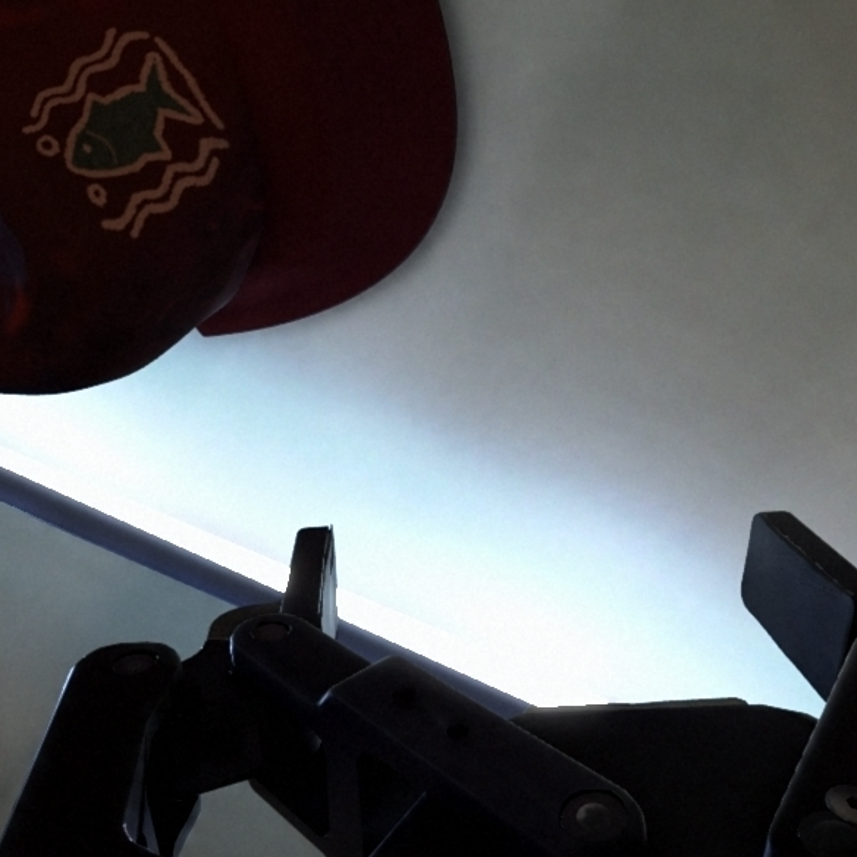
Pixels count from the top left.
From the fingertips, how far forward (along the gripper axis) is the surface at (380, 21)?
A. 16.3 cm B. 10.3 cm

A

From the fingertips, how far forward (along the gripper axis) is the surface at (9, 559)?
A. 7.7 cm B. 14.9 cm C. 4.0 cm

B

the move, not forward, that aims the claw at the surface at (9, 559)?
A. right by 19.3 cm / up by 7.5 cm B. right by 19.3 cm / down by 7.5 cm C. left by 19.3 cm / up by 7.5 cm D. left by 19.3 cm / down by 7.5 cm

D

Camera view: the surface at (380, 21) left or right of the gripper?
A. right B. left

B

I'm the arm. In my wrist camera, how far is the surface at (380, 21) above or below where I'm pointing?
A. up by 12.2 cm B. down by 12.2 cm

A

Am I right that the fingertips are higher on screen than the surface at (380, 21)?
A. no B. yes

A

